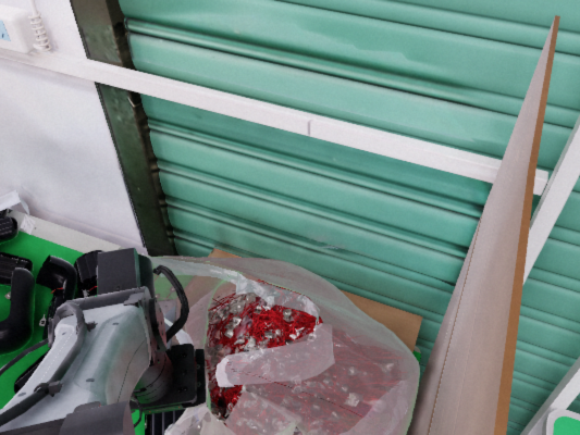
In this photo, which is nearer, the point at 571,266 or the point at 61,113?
the point at 571,266

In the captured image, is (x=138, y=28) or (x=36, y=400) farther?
(x=138, y=28)

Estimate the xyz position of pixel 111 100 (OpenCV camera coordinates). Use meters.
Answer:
(-0.250, -0.164, 0.728)

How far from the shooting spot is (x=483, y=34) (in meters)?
0.489

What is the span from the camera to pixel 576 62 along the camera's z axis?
470 millimetres

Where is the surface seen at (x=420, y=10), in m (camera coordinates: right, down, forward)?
(0.129, -0.204, 0.500)

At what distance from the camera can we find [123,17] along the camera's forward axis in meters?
0.656

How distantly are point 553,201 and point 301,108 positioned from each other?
0.305 metres

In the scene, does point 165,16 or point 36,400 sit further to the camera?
point 165,16

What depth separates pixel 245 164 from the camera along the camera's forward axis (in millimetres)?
730

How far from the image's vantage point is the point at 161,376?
52.9 cm

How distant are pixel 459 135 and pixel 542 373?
42.4cm

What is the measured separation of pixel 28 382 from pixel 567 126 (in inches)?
20.37

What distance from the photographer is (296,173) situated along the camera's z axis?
2.307 feet

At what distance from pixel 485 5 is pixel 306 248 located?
43.9 centimetres

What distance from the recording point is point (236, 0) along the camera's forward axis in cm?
57.3

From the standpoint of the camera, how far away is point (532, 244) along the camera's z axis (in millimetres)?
553
